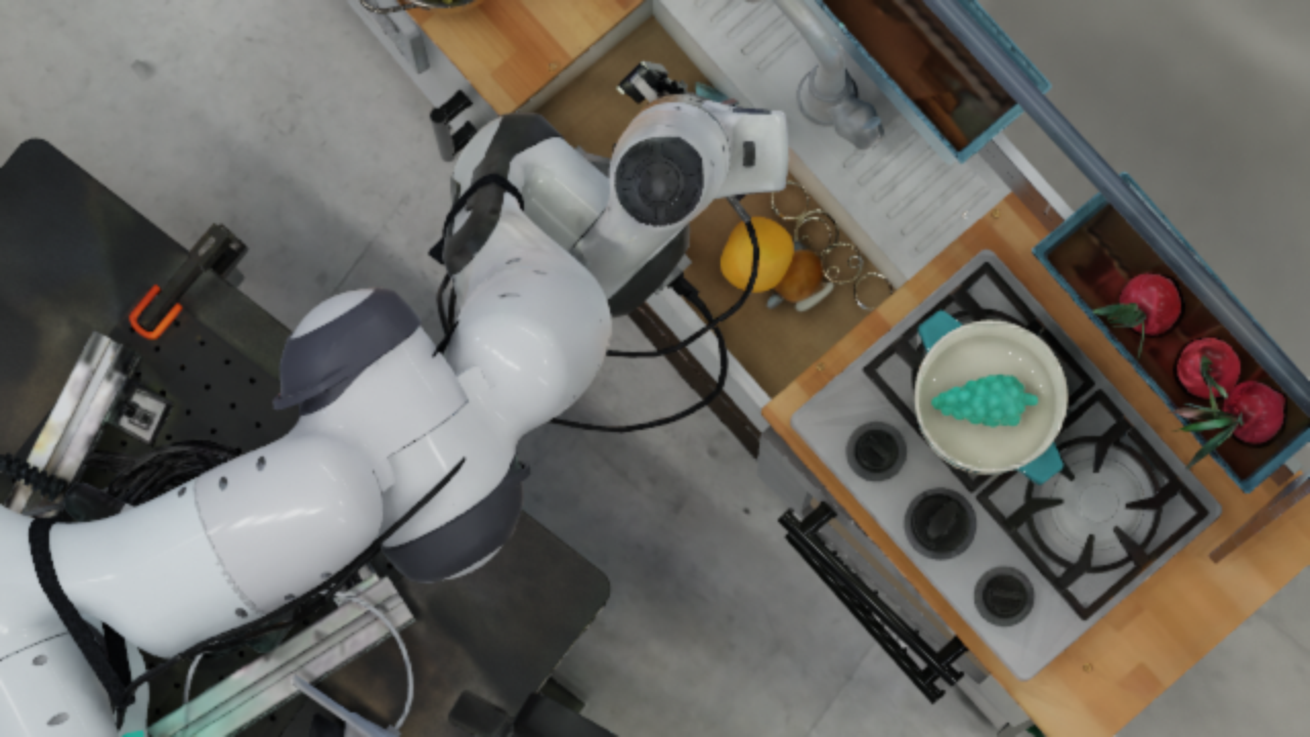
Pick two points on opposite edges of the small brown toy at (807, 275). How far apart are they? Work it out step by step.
Real size ≈ 5.0 cm
Opposite edges: (795, 308), (817, 253)
Size in the image = √((817 − 795)² + (308 − 253)²) = 59 px
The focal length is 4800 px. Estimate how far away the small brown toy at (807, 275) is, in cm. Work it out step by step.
Distance from the camera = focal length × real size / size in the image = 4800 × 5.0 / 59 = 406.8 cm
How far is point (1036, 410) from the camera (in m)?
3.938
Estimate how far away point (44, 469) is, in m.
3.766
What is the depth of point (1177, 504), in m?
3.955
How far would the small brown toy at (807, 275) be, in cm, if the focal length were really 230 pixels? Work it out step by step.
Distance from the camera = focal length × real size / size in the image = 230 × 5.0 / 59 = 19.5 cm
